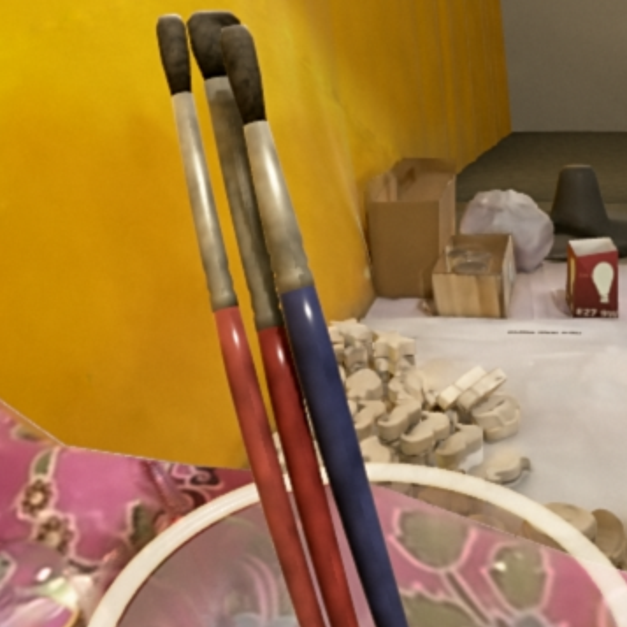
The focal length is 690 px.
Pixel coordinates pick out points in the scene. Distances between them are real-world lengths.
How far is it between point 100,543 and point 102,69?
1.659 ft

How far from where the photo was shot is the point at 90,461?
0.25 meters

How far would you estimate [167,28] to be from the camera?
4.26 inches

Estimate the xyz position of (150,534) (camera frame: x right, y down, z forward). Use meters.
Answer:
(-0.054, 0.069, 0.210)

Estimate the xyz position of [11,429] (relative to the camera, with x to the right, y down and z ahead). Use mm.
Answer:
(-130, 45, 275)

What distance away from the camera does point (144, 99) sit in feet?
2.18

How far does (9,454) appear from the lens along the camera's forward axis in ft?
0.85

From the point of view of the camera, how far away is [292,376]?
0.10 metres

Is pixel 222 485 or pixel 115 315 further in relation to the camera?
pixel 115 315

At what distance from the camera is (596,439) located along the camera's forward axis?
741 mm

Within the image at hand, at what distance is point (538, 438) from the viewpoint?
2.521 ft

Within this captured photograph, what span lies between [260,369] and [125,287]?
26.2 cm

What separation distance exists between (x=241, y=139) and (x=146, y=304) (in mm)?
559

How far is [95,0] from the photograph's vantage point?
0.58 metres

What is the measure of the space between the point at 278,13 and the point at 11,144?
680mm
